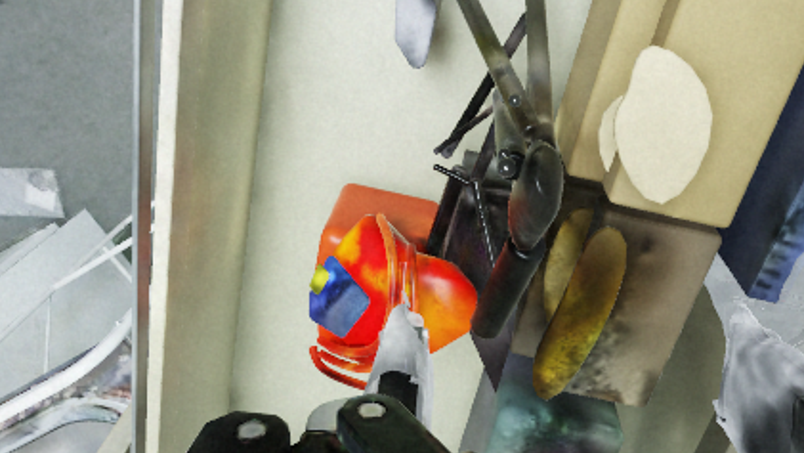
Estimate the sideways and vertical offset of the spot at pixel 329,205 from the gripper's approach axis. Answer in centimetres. Left 10.8 centimetres / down 5.1 centimetres.
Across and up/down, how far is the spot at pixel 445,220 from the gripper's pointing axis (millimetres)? Left 25 millimetres / down 36 millimetres.
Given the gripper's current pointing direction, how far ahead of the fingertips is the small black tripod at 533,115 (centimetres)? 12.4 centimetres.
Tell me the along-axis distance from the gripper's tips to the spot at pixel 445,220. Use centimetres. 24.3 centimetres.
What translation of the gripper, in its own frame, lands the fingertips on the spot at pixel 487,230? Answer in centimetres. Left 0.2 centimetres / down 3.5 centimetres / forward 22.0 centimetres.
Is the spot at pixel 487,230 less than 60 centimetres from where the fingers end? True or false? True.
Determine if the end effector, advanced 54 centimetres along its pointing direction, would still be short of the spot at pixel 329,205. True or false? False.
